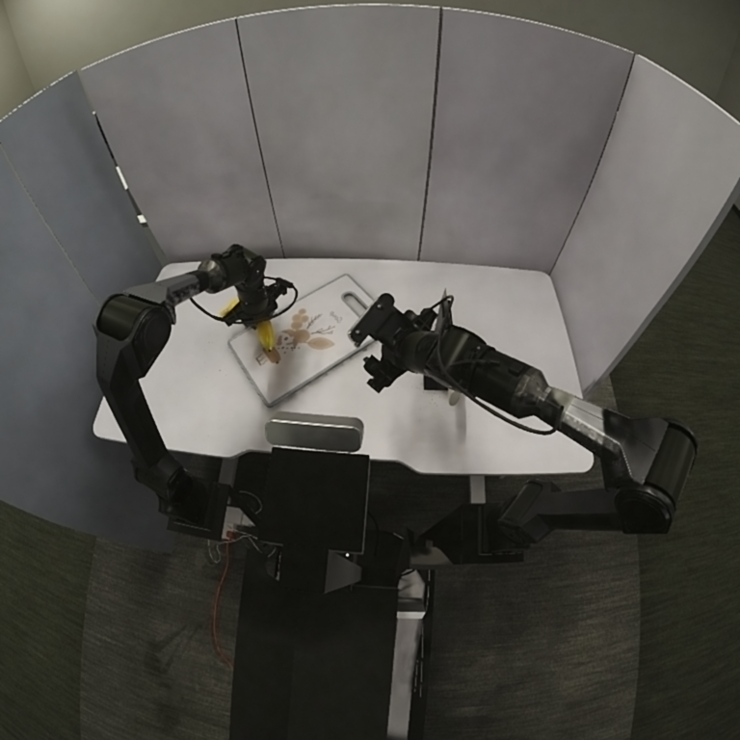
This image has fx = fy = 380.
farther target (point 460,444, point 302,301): point 302,301
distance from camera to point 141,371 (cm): 40.5
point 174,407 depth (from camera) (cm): 79.8
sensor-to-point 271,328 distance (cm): 79.9
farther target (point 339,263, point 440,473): point 339,263
